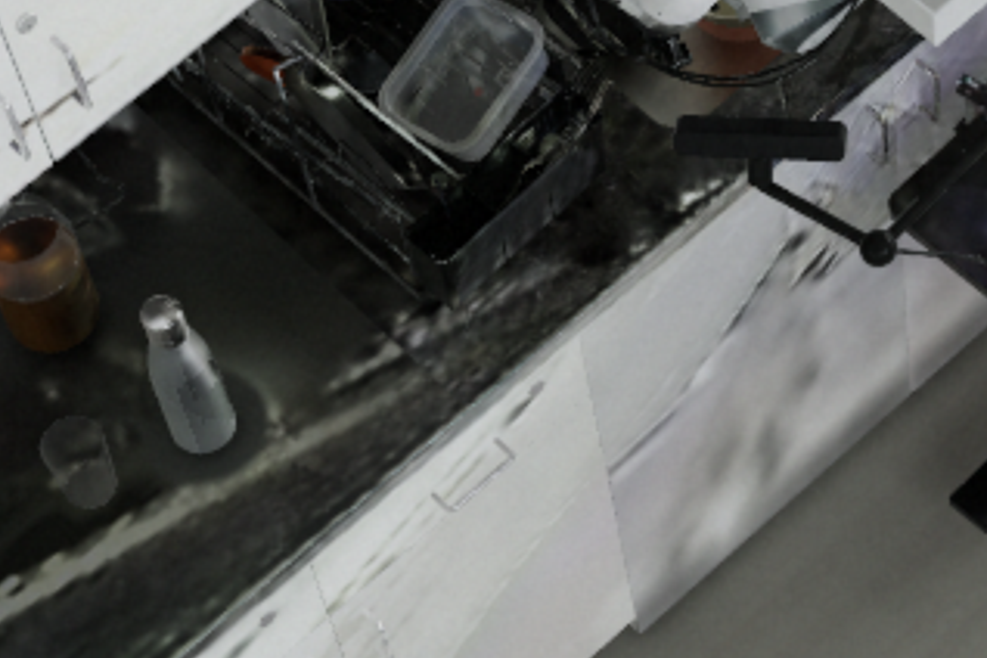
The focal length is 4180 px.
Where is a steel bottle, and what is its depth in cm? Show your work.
Position in the image: (193, 364)
Edge pixels: (152, 385), (214, 362)
Span in pixels = √((214 - 152)² + (385 - 362)²) = 66 px
Actual span ≈ 7.0 cm
Depth = focal length × actual span / span in pixels = 4180 × 7.0 / 66 = 443.3 cm
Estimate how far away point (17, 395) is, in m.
4.60
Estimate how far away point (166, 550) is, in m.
4.50
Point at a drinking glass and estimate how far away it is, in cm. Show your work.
Position in the image: (76, 464)
Edge pixels: (64, 419), (94, 508)
Span in pixels = √((94 - 64)² + (508 - 419)²) = 94 px
Actual span ≈ 10.6 cm
Depth = focal length × actual span / span in pixels = 4180 × 10.6 / 94 = 471.4 cm
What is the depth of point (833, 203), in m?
4.93
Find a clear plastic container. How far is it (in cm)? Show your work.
Position in the image: (470, 100)
Edge pixels: (422, 136), (514, 6)
Span in pixels = √((514 - 422)² + (136 - 6)²) = 159 px
Actual span ≈ 17.6 cm
Depth = focal length × actual span / span in pixels = 4180 × 17.6 / 159 = 462.7 cm
